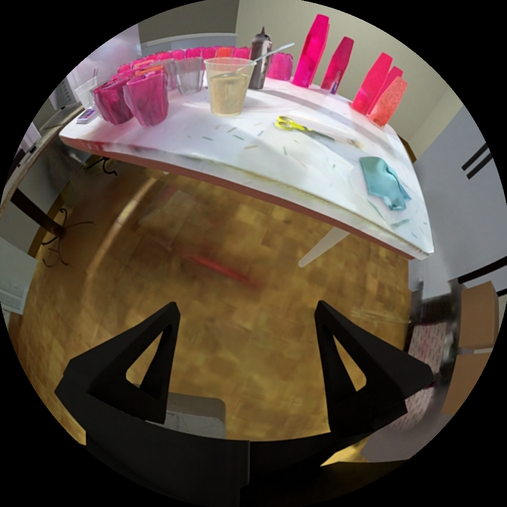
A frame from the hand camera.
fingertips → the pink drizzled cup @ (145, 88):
38 centimetres.
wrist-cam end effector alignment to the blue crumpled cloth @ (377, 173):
25 centimetres right, 9 centimetres up.
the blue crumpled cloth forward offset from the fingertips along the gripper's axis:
24 centimetres.
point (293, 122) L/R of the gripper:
Right.
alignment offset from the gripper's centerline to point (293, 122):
9 centimetres right, 17 centimetres up.
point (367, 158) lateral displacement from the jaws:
24 centimetres right.
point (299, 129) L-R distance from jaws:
10 centimetres right.
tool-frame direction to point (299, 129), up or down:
Up.
